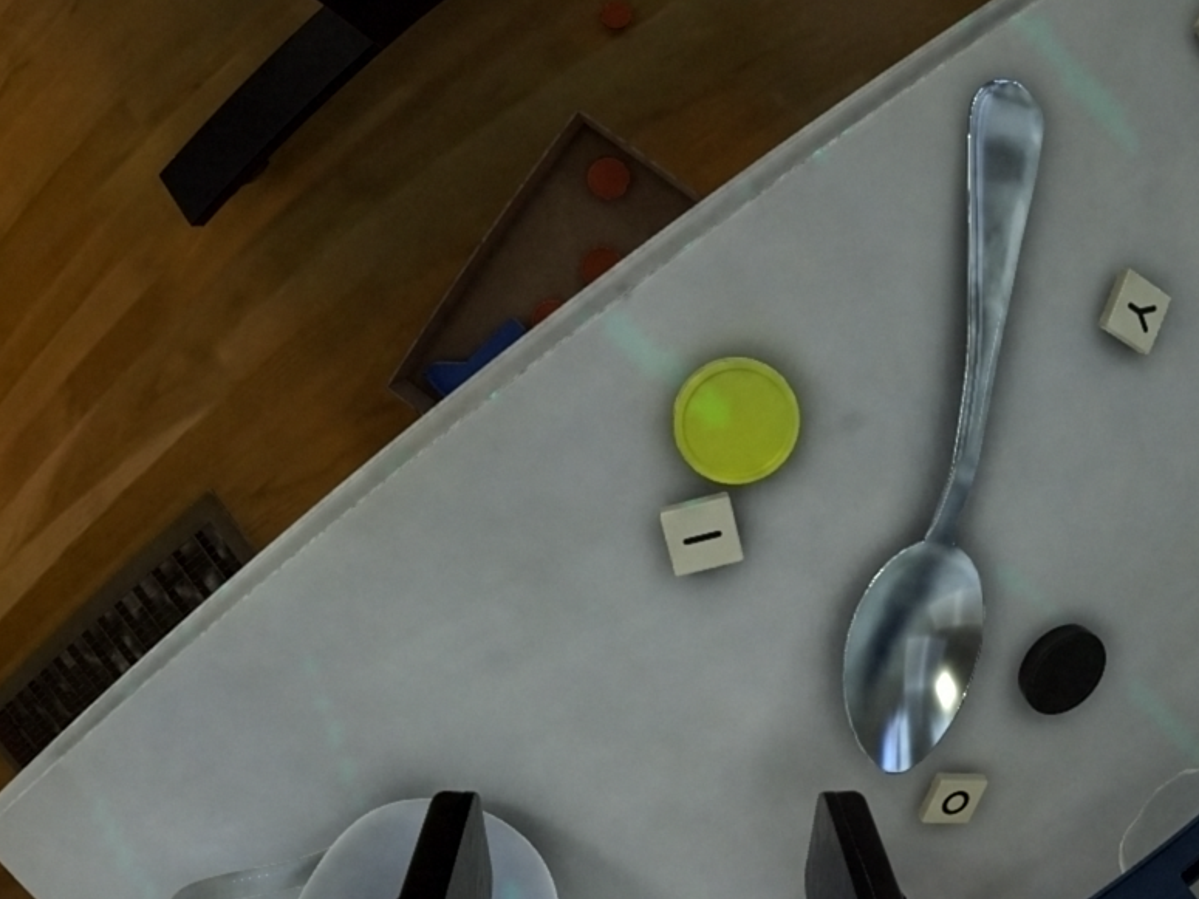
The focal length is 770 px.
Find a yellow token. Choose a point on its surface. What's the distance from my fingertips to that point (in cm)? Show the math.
Where the fingertips would meet: at (649, 830), depth ~ 10.3 cm
Yellow token: at (715, 417), depth ~ 19.6 cm
Ahead = object depth - fingertip depth = 19.6 - 10.3 = 9.3 cm
Right of the fingertips ~ 1.8 cm
Down from the fingertips ~ -6.1 cm
Distance = sqrt(ahead**2 + right**2 + down**2) = sqrt(9.3**2 + 1.8**2 + (-6.1)**2) = 11.3 cm
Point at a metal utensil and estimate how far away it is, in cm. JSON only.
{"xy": [902, 641], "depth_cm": 21.2}
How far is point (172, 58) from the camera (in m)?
0.748
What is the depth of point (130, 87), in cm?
75.3
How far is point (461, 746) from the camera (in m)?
0.223
